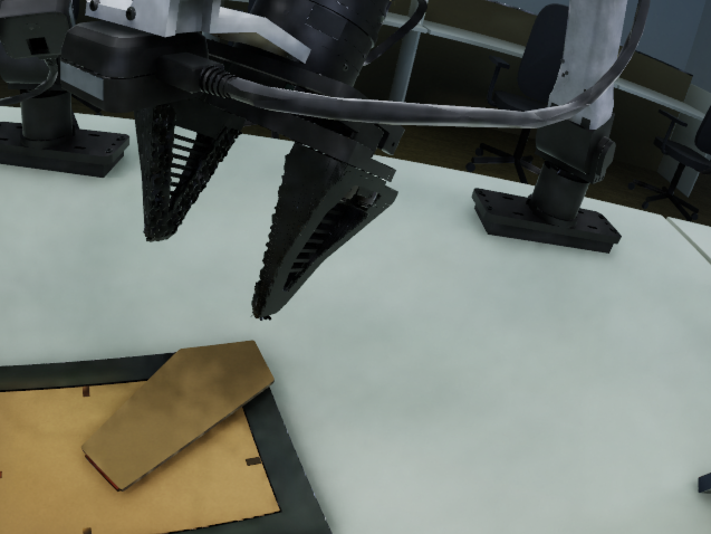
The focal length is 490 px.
[request] Distance between the surface at (271, 515) and the surface at (543, 362) please
In inches, please. No need to be exact. Return JSON.
[reply] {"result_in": 10}
[request] The surface at (183, 189) from the surface at (371, 391), distance in inches? No need to be exact. Return JSON.
[reply] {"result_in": 7}
[request] Which one is closer to the lens, the surface at (634, 466) or the surface at (271, 515), in this image? Return JSON.
[reply] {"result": "surface at (271, 515)"}
[request] Between the surface at (543, 362) and the surface at (371, 391), what's closest to the camera? Return JSON.
[reply] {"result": "surface at (371, 391)"}
